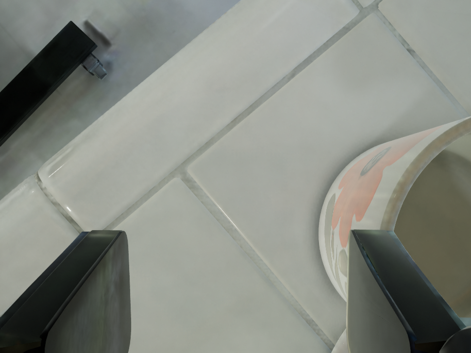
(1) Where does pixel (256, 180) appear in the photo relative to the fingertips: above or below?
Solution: Pixel (256, 180) appears above the fingertips in the photo.
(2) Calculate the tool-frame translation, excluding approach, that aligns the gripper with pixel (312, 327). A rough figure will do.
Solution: The move is 3 centimeters right and 8 centimeters down.
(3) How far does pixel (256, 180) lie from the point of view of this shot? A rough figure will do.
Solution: Estimated at 24 centimeters.
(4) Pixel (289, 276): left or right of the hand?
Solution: Right.
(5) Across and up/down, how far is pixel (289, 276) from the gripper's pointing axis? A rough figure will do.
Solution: The in-plane displacement from the gripper axis to pixel (289, 276) amounts to 2 centimeters right and 6 centimeters down.
